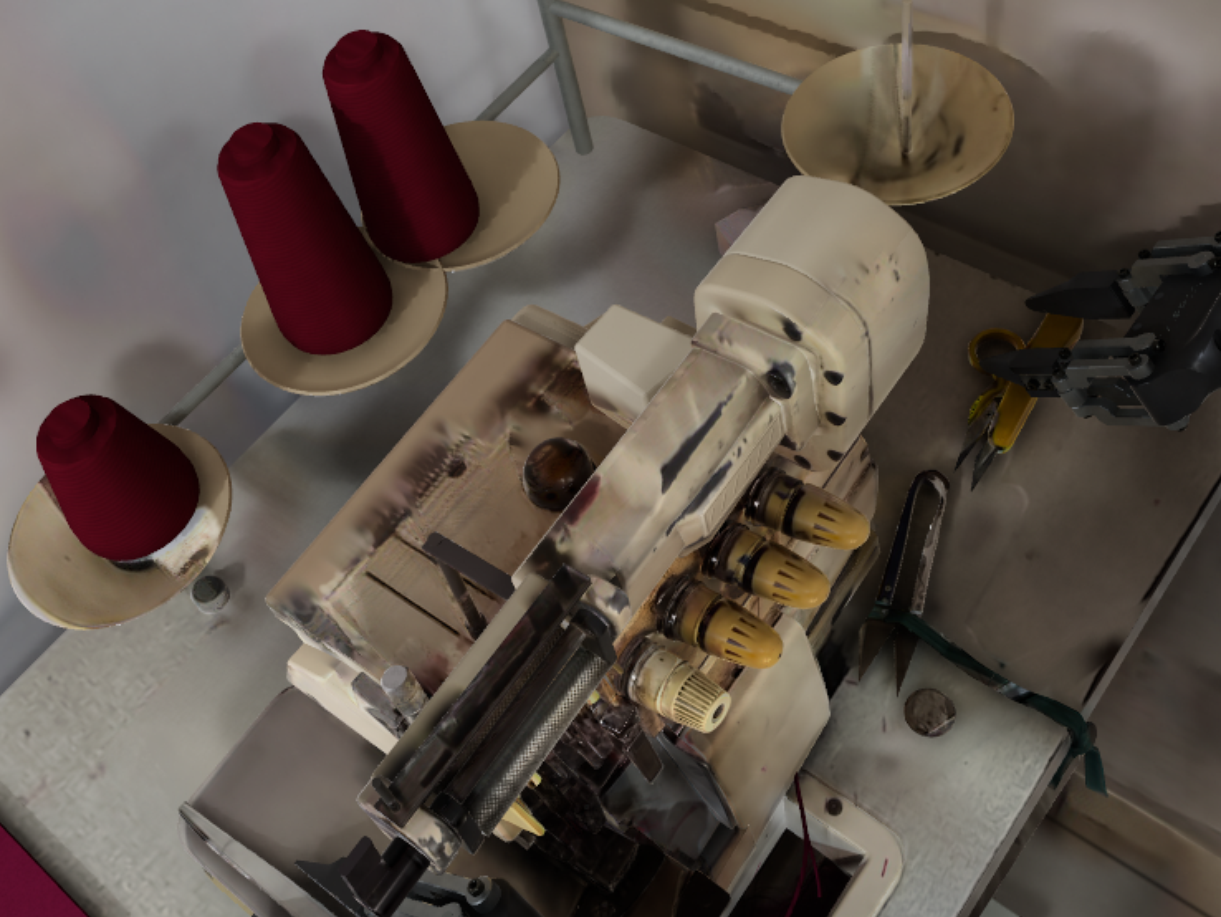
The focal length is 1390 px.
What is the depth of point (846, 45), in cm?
77.5
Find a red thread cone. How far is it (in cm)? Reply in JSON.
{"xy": [419, 159], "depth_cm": 66.5}
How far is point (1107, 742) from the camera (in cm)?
118.4
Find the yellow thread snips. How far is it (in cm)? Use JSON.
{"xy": [1066, 326], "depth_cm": 71.0}
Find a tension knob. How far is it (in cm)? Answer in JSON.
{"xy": [660, 686], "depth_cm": 47.0}
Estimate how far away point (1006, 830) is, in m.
0.580
